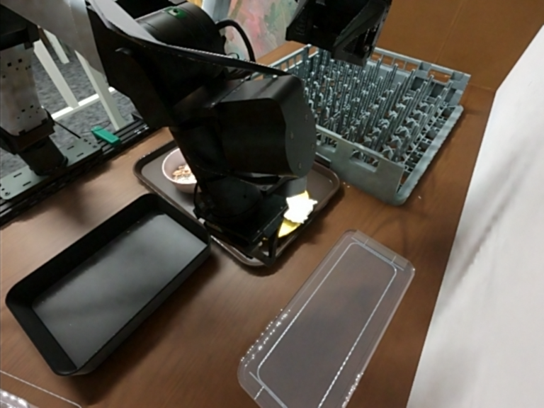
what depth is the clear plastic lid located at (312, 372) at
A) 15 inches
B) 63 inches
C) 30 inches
A
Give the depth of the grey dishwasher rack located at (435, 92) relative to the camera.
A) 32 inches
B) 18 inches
A
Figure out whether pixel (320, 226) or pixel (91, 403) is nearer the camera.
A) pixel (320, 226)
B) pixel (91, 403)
B
